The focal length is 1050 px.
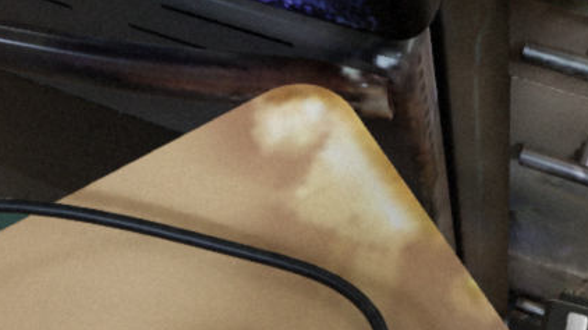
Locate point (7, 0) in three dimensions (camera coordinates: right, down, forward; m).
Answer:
(-0.158, -0.091, 0.574)

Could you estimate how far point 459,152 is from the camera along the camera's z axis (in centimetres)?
58.3

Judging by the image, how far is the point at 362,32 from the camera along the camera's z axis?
45.1cm

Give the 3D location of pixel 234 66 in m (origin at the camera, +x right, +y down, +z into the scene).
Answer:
(-0.027, -0.045, 0.476)

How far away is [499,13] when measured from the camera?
564 mm

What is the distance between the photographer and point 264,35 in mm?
473

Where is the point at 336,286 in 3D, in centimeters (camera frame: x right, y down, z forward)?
(1.3, 3.8, 33.2)

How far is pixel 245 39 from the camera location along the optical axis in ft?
1.59

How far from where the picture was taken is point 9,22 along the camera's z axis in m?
0.51

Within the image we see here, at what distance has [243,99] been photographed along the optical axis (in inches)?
19.12

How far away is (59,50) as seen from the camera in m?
0.50

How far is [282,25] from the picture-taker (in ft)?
1.52
